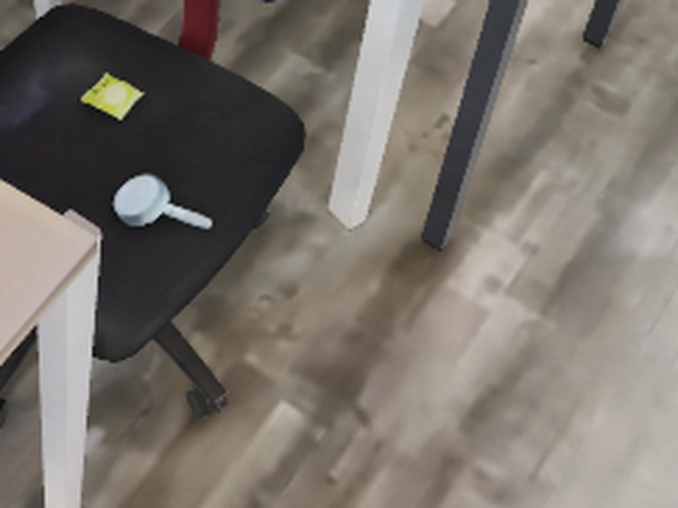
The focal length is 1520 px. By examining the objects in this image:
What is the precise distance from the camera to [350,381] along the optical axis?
253.7 cm

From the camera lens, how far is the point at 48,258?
5.593ft

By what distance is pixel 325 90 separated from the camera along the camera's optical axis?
2.879 m

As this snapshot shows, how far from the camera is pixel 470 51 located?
9.775 ft

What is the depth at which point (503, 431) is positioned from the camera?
8.274ft

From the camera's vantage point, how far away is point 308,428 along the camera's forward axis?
247.7 centimetres

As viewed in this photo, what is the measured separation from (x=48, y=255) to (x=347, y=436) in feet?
2.932

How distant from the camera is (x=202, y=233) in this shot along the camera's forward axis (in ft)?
6.978

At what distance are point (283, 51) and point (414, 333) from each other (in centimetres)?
65.3

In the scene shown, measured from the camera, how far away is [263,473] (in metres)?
2.422

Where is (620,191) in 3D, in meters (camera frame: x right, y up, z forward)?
(0.507, 0.114, 2.833)

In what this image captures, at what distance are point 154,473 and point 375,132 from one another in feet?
2.137

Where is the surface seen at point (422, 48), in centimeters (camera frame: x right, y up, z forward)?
(15.9, 39.6, 296.9)

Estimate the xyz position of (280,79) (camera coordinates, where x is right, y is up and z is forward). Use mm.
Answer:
(-111, 330, 2880)

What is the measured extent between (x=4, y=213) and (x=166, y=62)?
62.6 centimetres

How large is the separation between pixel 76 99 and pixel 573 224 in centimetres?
98.4

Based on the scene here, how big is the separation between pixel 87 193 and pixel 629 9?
139.1 cm

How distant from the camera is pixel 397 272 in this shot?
267.1 cm
